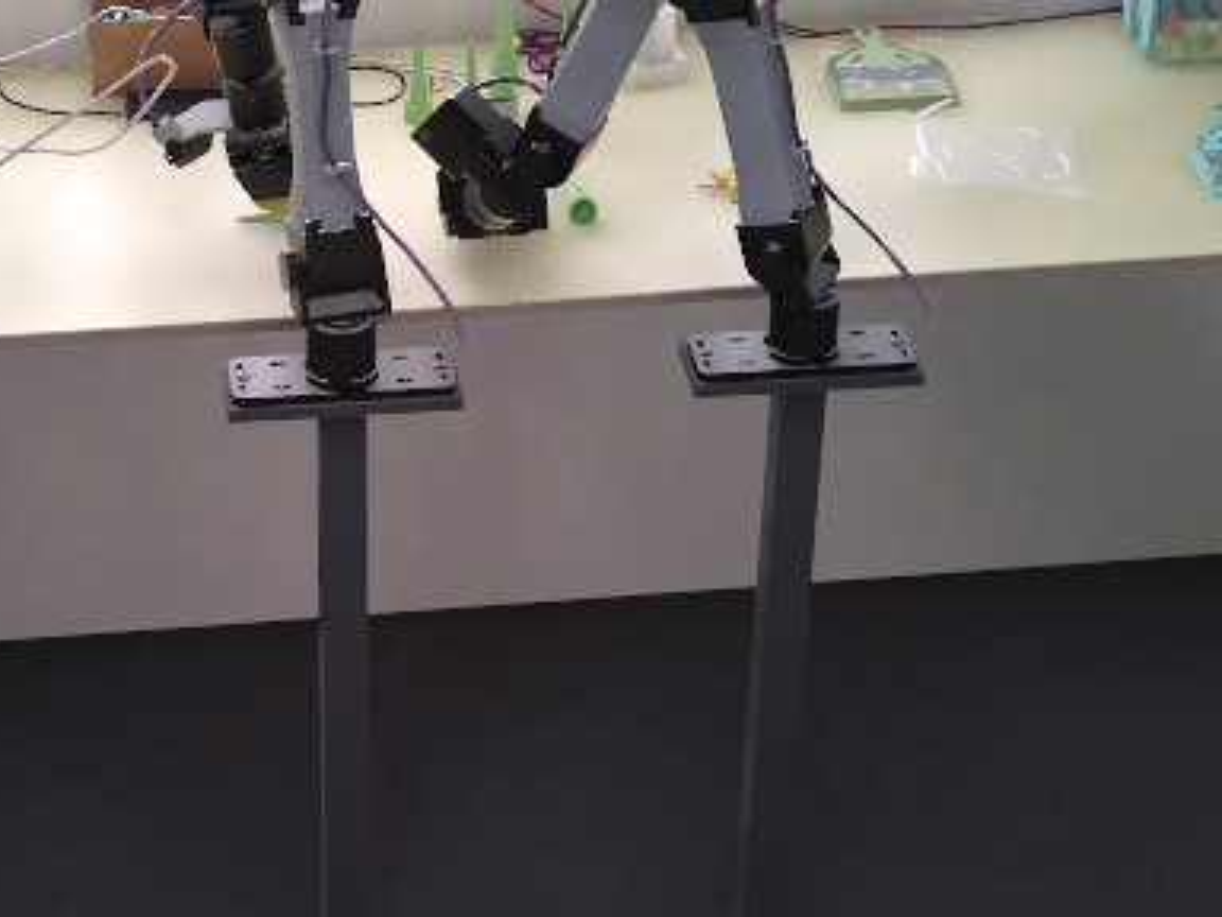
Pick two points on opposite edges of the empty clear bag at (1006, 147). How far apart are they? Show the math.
Real size ≈ 15.9 cm
Edge pixels: (917, 137), (1075, 156)
Apparent size = sqrt((1075 - 917)^2 + (156 - 137)^2) = 159 px
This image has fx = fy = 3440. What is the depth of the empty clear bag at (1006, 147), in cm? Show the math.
Depth = focal length * real size / apparent size = 3440 * 15.9 / 159 = 344.0 cm
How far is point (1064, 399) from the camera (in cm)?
405.2
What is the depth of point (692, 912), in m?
3.627
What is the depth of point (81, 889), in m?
3.650
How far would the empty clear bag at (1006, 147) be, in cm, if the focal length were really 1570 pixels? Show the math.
Depth = focal length * real size / apparent size = 1570 * 15.9 / 159 = 157.0 cm
